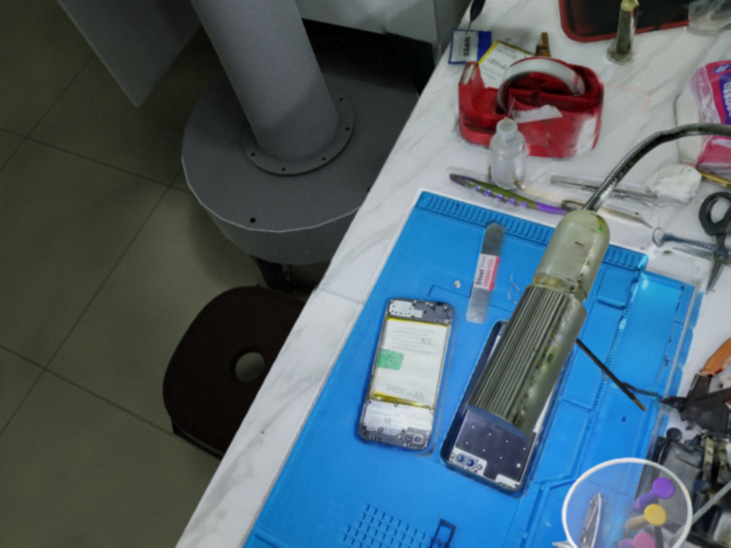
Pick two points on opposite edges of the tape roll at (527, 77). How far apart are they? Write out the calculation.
Physical size ≈ 8.2 cm
Edges: (498, 88), (577, 71)
Size in the image = √((577 − 498)² + (88 − 71)²) = 81 px
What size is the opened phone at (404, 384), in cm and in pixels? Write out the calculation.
Physical size ≈ 15.3 cm
Edges: (392, 446), (421, 299)
Size in the image = √((421 − 392)² + (446 − 299)²) = 150 px
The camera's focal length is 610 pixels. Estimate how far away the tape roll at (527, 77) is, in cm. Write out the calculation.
Distance from the camera = focal length × physical size ÷ size in the image = 610 × 8.2 ÷ 81 = 61.8 cm
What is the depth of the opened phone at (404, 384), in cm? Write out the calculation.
Distance from the camera = focal length × physical size ÷ size in the image = 610 × 15.3 ÷ 150 = 62.2 cm
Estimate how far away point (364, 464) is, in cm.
58.8
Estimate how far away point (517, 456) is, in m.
0.563
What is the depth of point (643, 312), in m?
0.606
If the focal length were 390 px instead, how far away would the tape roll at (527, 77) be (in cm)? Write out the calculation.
Distance from the camera = focal length × physical size ÷ size in the image = 390 × 8.2 ÷ 81 = 39.5 cm
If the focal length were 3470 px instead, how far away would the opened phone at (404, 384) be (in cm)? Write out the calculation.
Distance from the camera = focal length × physical size ÷ size in the image = 3470 × 15.3 ÷ 150 = 353.9 cm
